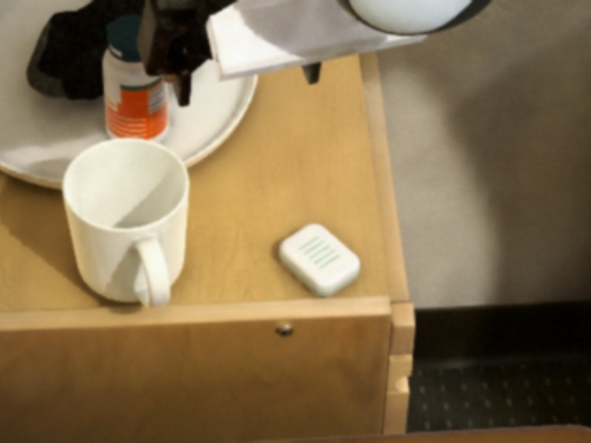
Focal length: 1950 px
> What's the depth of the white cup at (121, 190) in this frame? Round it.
1.5 m
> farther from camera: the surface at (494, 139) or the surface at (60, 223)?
The surface at (494, 139)
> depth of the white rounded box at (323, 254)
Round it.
1.5 m
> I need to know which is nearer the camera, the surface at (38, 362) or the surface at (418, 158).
The surface at (38, 362)
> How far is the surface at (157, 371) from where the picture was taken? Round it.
1.5 m
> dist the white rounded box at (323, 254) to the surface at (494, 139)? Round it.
0.6 m
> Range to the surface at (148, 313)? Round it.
1.5 m
